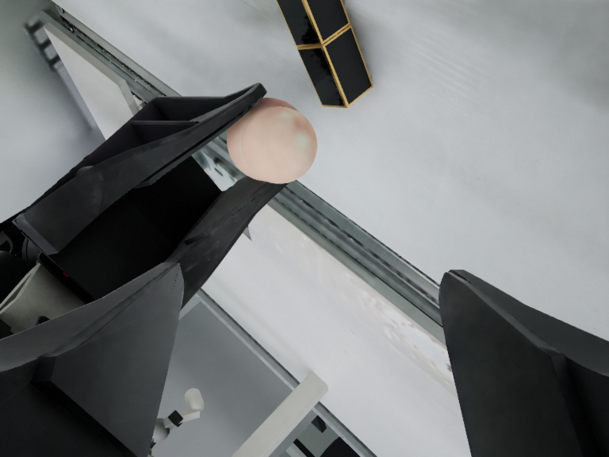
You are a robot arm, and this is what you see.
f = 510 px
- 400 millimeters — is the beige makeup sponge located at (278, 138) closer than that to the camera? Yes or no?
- yes
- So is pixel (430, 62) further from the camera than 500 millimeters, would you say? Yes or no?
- no
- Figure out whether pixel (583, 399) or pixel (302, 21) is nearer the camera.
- That would be pixel (583, 399).
